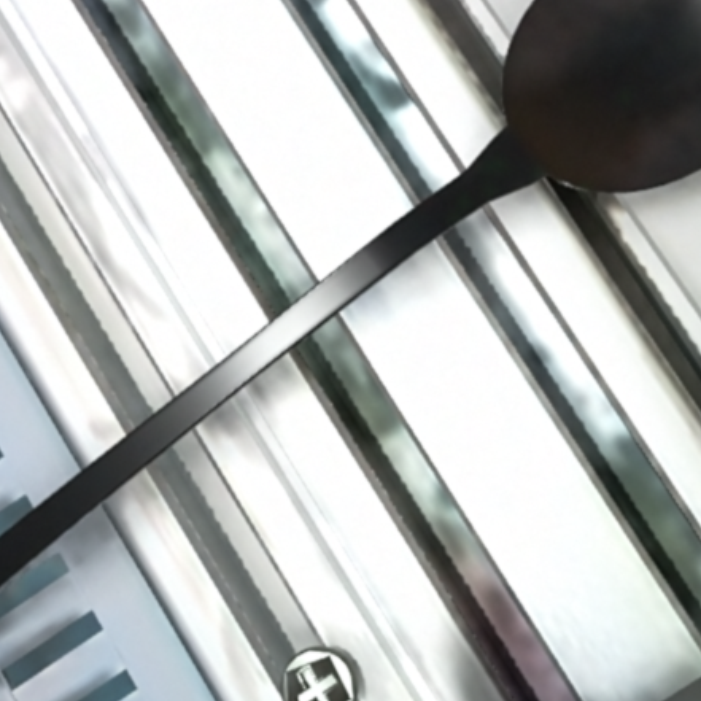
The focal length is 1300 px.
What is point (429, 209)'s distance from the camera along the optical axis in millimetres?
193

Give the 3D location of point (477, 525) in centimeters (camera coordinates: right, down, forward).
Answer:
(2.0, 2.7, 20.5)

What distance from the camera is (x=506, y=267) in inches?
8.43

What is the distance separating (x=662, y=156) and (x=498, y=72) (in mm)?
47

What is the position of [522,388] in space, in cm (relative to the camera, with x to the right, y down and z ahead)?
(2.7, 0.6, 20.4)

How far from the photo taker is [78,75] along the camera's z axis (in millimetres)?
221

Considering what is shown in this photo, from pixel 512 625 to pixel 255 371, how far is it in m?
0.060

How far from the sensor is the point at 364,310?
21.0cm

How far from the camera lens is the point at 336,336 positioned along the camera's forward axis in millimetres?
220

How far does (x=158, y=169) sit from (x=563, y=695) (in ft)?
0.355

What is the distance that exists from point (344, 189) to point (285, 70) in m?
0.022

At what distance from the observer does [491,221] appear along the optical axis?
0.704 ft

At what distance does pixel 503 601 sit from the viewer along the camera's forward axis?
21.4cm

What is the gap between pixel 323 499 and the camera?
0.692 ft

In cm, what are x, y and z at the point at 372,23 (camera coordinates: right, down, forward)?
(0.4, -5.4, 21.0)

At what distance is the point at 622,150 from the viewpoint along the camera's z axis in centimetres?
19.5

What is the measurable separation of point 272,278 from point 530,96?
5.5 cm
